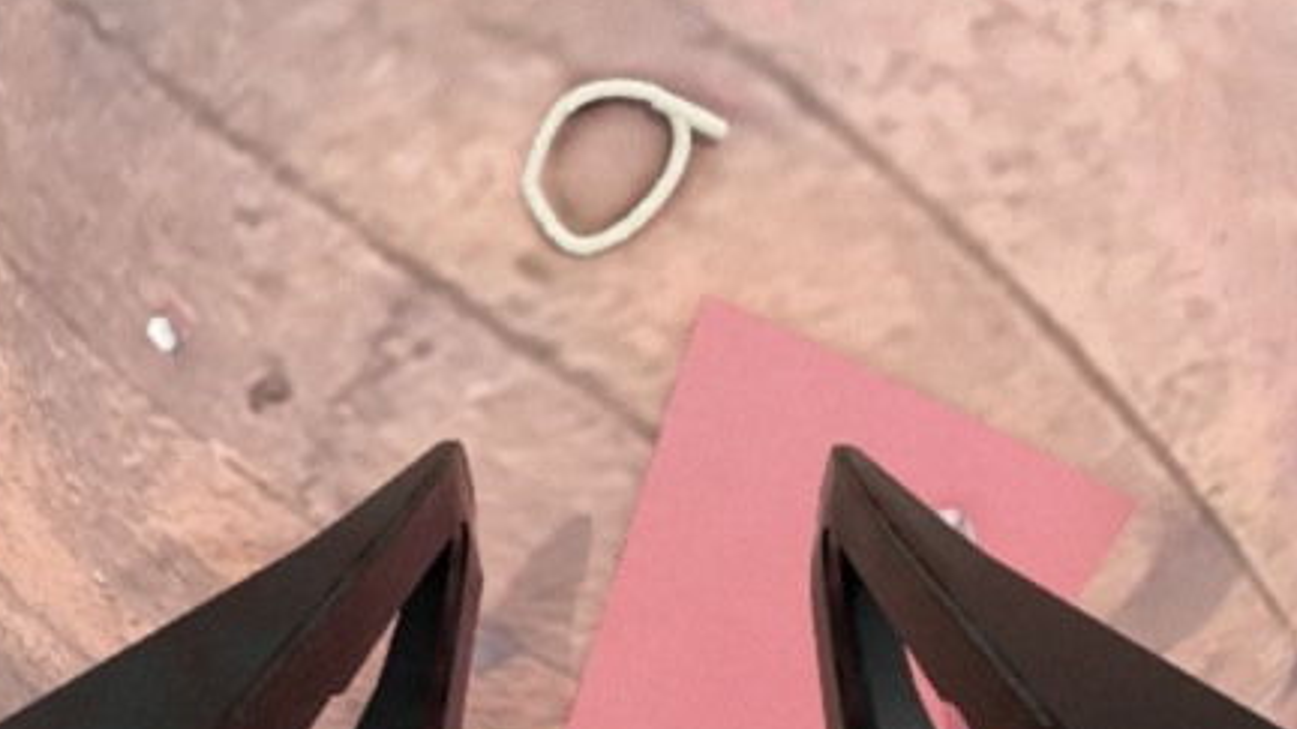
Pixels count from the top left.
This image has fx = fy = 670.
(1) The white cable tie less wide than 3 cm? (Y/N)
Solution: N
